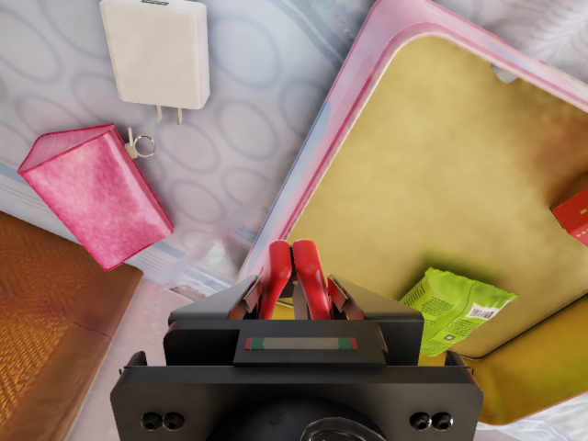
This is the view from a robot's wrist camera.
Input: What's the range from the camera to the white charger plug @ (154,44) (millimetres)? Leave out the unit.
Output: 189
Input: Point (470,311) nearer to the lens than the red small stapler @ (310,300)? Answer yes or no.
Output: no
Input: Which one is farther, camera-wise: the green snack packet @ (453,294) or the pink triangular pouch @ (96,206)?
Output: green snack packet
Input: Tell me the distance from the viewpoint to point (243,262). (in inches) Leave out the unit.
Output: 13.4
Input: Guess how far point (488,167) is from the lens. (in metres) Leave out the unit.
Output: 0.242
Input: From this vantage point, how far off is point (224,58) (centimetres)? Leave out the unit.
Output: 21.8
